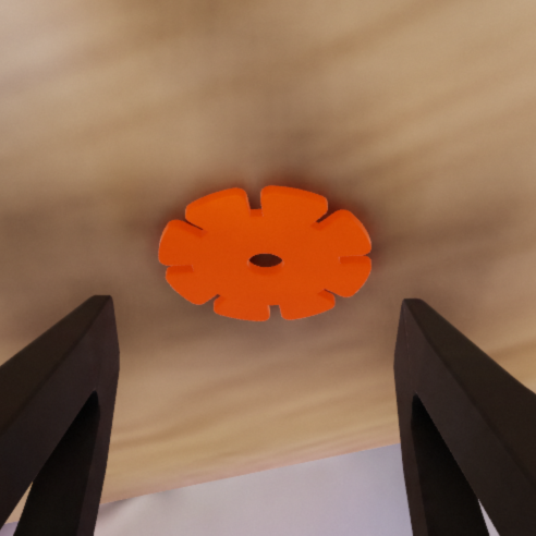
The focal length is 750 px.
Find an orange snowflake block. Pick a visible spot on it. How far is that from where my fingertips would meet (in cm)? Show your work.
Where the fingertips would meet: pixel (257, 327), depth ≈ 11.8 cm
Orange snowflake block: pixel (211, 251), depth ≈ 11.4 cm
Forward = object depth - fingertip depth = 11.4 - 11.8 = -0.4 cm
Right of the fingertips ≈ -0.7 cm
Down from the fingertips ≈ -1.2 cm
Straight-line distance = √(forward² + right² + down²) = √((-0.4)² + (-0.7)² + (-1.2)²) = 1.4 cm
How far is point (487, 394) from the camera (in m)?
0.080
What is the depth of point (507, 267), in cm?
12.1
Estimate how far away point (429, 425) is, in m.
0.106
